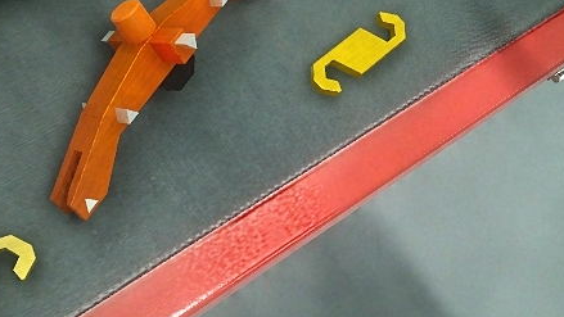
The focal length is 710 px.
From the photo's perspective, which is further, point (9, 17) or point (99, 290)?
point (9, 17)

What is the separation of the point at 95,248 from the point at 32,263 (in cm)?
3.3

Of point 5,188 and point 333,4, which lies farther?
point 333,4

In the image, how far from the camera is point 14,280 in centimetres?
36.0

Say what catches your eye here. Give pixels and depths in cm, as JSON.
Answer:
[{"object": "link", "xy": [365, 51], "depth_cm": 45.1}, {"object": "beam", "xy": [140, 55], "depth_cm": 37.5}]

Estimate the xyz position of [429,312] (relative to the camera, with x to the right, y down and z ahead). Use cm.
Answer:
(26.1, 27.3, 126.0)

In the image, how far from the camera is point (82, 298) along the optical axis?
366mm

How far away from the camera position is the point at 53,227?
14.71 inches

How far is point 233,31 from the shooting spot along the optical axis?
1.451 feet

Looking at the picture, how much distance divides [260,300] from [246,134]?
0.810 metres

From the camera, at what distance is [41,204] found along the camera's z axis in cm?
37.6

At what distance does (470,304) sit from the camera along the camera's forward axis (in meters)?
1.286

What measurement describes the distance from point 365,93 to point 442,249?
36.08 inches

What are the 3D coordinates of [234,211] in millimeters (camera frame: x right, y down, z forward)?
(-27, 30, 402)

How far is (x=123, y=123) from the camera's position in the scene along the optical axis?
1.222 feet

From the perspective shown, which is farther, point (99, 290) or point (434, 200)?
point (434, 200)

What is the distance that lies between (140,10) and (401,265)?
0.987 meters

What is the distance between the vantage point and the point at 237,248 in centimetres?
39.8
